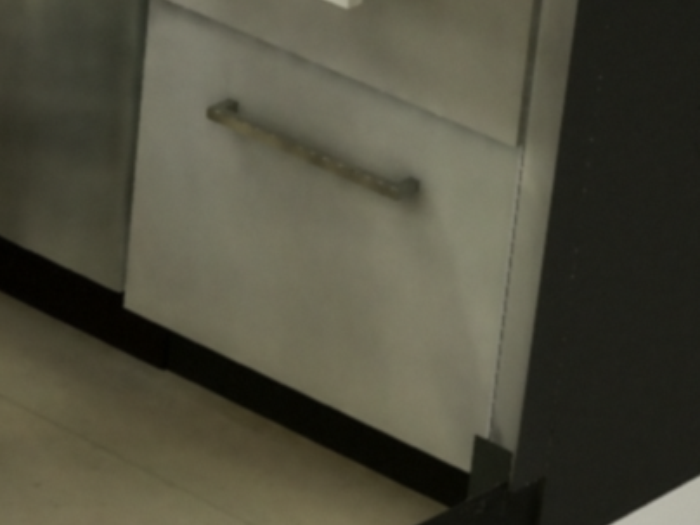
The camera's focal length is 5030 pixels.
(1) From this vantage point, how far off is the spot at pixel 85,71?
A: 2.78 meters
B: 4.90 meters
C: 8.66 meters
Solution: B
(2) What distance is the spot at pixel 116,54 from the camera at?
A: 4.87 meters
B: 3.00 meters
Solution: A
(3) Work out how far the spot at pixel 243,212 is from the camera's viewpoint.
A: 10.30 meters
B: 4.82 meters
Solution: B
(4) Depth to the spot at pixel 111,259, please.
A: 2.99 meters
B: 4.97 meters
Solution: B
